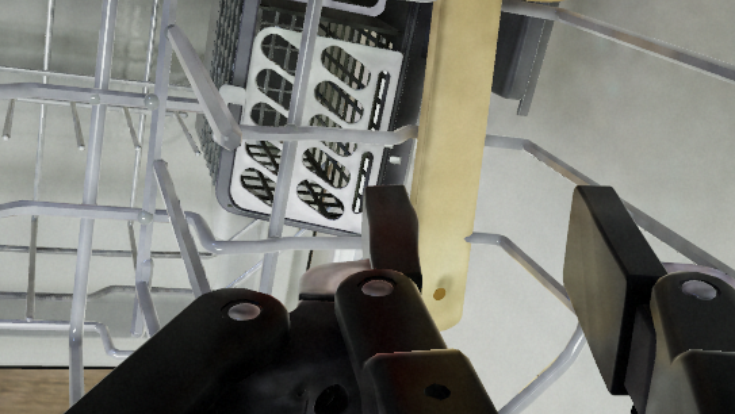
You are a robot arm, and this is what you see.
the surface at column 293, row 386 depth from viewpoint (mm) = 120
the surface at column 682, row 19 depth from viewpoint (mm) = 417
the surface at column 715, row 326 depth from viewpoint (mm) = 119
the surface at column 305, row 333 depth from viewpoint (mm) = 124
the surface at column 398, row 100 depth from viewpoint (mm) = 409
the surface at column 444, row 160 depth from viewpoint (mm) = 268
